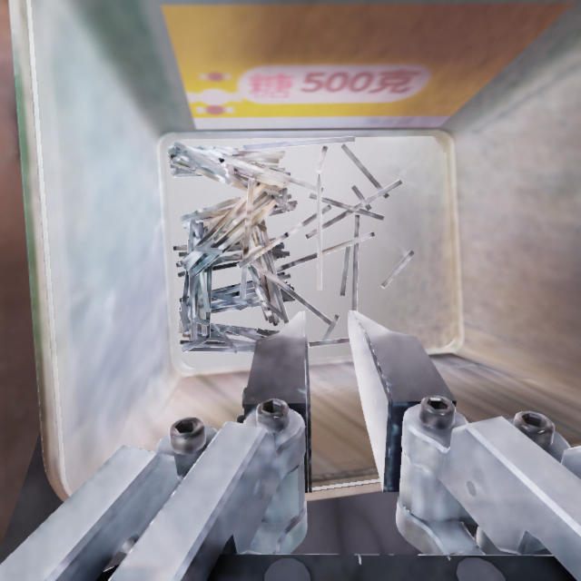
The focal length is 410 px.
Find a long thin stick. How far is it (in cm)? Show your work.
Position in the image: (243, 262)
Edge pixels: (237, 267), (316, 215)
Apparent span = sqrt((316 - 237)^2 + (267 - 215)^2) = 95 px
True span ≈ 5.2 cm
Depth = focal length * true span / apparent span = 410 * 5.2 / 95 = 22.4 cm
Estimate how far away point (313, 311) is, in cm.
22.6
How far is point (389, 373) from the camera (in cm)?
8.2
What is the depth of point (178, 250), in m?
0.217
